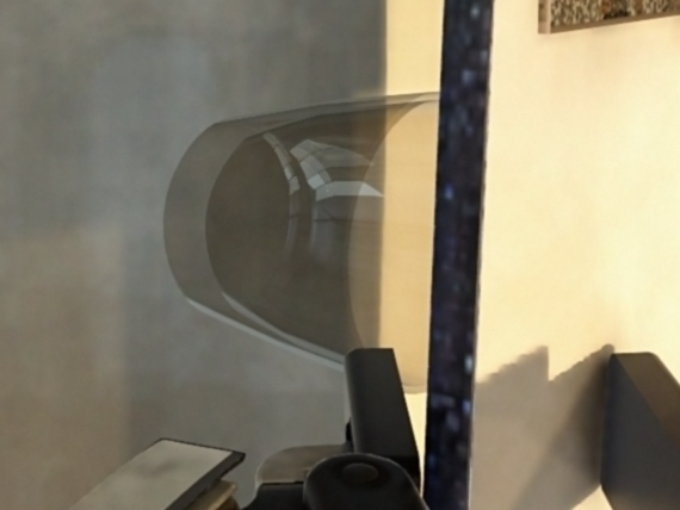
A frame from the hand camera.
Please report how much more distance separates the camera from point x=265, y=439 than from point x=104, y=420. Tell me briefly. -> Roughly 5.5cm.
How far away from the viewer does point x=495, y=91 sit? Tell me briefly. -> Around 13.7cm.
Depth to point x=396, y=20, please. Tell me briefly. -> 39.6cm from the camera.
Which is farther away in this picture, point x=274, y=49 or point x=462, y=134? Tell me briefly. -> Point x=274, y=49, by depth.
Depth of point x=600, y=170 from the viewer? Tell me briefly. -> About 16.1cm.
